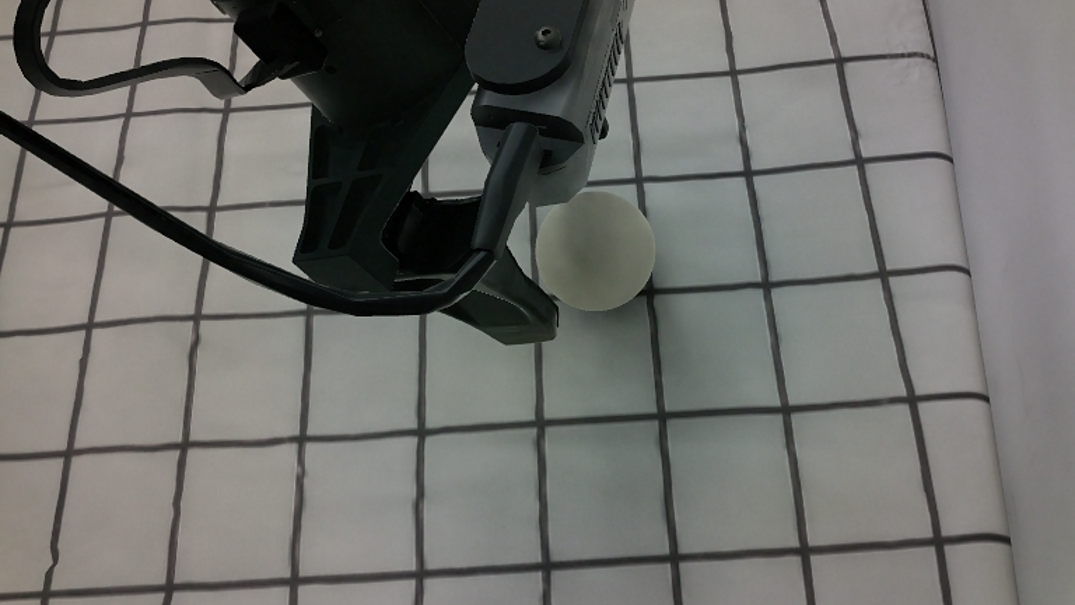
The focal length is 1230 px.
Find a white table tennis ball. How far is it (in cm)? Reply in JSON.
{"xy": [595, 242], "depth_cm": 39.2}
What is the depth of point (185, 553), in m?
0.389
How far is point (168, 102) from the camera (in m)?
0.483
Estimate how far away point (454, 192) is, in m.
0.453
